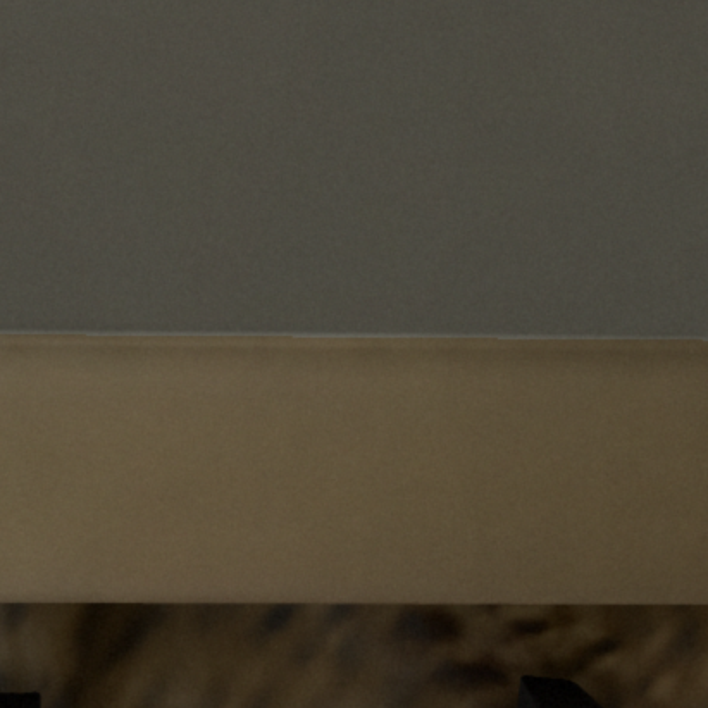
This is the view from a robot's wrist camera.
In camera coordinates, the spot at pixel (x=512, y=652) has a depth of 0.10 m.
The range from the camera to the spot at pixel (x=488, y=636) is 0.10 m.
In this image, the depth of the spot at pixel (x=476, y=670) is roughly 0.10 m.
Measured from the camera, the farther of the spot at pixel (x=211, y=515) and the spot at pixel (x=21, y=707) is the spot at pixel (x=21, y=707).
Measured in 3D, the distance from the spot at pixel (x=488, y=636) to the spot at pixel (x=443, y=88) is 0.06 m.
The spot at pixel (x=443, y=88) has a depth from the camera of 0.05 m.
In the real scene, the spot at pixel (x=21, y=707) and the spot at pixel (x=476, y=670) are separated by 0.04 m, point to point.
